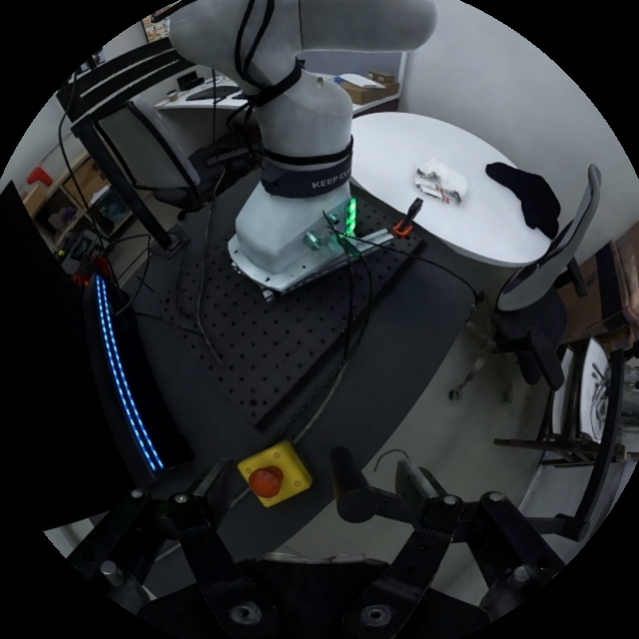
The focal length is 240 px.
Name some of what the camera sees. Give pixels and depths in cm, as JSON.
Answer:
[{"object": "office chair", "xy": [524, 323], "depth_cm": 71.4}, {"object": "black cloth garment", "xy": [538, 210], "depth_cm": 53.9}, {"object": "stop button", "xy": [270, 481], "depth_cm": 22.5}, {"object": "white towel", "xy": [441, 184], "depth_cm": 55.9}]

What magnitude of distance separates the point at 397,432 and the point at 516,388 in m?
0.828

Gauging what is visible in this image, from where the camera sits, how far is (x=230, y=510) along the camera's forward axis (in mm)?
279

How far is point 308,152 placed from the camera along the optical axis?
218mm

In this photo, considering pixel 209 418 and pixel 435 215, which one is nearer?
pixel 209 418

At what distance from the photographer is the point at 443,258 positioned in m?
0.429

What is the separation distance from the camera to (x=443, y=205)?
56.3 centimetres

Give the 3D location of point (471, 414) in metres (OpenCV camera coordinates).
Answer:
(0.820, 0.513, 1.044)

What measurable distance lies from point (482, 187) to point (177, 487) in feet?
3.756

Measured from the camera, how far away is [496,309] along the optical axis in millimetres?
765

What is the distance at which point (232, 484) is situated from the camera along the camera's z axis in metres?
0.095

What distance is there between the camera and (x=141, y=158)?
2.193ft

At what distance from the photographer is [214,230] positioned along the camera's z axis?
0.457 m

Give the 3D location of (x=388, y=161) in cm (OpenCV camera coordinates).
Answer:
(22.2, -50.6, 63.1)

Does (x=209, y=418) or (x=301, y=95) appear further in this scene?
(x=209, y=418)

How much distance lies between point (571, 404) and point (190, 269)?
4.718ft

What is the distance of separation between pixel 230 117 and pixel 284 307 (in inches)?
11.22

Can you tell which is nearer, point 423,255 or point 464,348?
point 423,255
